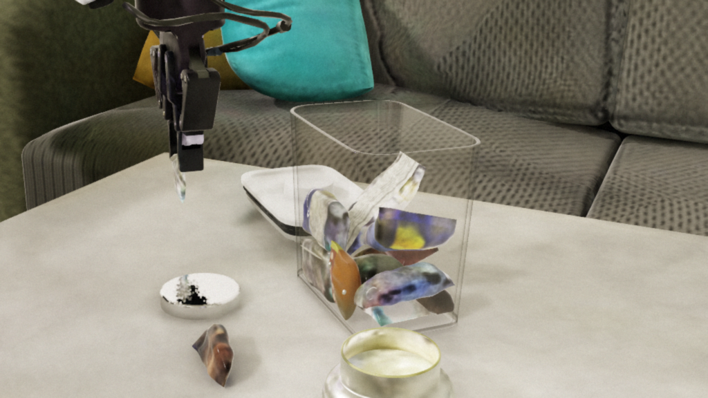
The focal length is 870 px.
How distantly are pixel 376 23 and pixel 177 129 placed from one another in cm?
90.1

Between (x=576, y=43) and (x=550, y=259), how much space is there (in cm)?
74.9

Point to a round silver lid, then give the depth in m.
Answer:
(178, 294), 0.689 m

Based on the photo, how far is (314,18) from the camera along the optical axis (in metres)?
1.41

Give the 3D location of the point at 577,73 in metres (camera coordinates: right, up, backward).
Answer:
(0.377, 0.212, -1.469)

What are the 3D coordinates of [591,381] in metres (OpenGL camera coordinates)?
(0.165, -0.127, -0.606)

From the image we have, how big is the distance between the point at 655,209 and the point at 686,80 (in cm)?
35.5

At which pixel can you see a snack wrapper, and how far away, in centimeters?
(413, 289), 63.9 centimeters

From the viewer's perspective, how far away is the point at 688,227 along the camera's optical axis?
1101 mm

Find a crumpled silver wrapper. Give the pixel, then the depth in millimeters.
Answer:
[181, 190], 791 millimeters

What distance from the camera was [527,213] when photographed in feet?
3.06

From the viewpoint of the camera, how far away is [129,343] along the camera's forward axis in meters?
0.64

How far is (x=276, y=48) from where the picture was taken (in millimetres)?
1352

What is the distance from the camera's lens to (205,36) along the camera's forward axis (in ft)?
4.95

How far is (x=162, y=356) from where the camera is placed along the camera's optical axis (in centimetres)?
62.3

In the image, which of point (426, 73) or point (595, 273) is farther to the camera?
point (426, 73)

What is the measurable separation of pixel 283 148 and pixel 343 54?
29.2 cm

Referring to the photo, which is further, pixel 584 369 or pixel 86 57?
pixel 86 57

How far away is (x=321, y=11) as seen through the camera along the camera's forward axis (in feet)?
4.74

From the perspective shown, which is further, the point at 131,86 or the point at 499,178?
the point at 131,86
